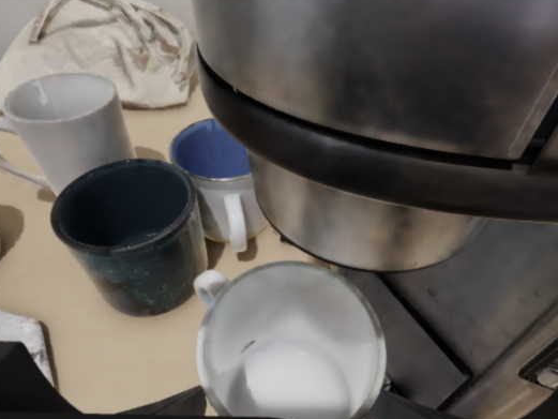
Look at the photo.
The depth of the tall white mug located at (92, 134) exceeds that of the spot at (336, 264) by 0.221m.
The dark mug located at (109, 238) is at a depth of 0.338m.
The distance between the camera and the spot at (372, 312) comes out to 0.156m.
The spot at (179, 83) is at a depth of 0.550m.
Comparing how far the spot at (33, 272) and the spot at (325, 303) are from the camera, the nearer is the spot at (325, 303).
Seen from the camera, the spot at (389, 237) lies at a depth of 0.077m.
Measured from the camera, the spot at (106, 273) is 0.258m away.
